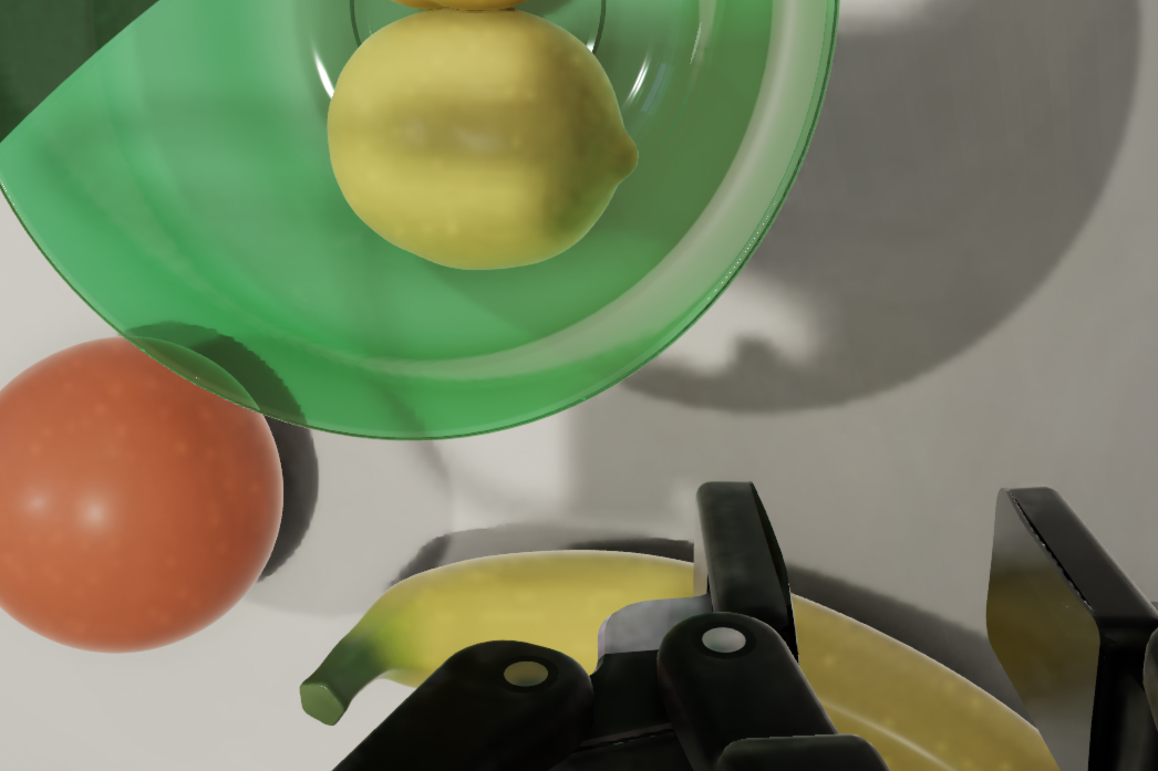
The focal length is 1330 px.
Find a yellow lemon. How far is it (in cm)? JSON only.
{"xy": [469, 104], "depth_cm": 25.0}
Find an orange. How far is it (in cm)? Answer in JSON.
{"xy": [113, 551], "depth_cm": 27.4}
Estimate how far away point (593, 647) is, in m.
0.292
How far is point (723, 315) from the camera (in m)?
0.310
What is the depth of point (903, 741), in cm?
28.9
